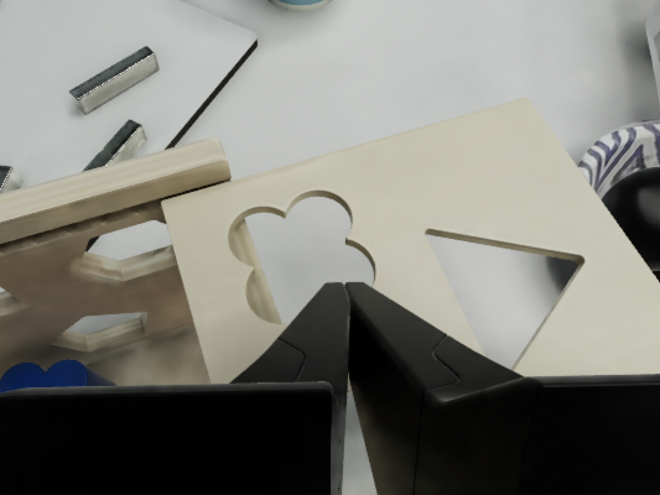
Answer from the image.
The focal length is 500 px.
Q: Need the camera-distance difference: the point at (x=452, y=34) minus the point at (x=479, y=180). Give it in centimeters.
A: 21.9 centimeters.
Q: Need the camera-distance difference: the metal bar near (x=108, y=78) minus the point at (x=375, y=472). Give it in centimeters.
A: 23.2 centimeters.
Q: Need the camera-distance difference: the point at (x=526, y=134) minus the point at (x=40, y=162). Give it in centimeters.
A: -13.0 centimeters.
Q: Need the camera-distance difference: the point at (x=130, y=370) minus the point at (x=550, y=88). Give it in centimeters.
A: -11.1 centimeters.
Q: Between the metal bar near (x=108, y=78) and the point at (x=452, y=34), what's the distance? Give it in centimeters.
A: 25.1 centimeters or so.
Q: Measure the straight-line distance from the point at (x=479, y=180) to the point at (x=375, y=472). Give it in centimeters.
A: ~10.8 centimeters
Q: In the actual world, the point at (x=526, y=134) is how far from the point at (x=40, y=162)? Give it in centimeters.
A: Estimated: 27.9 centimeters.
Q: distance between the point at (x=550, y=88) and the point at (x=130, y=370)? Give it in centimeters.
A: Estimated: 33.4 centimeters.
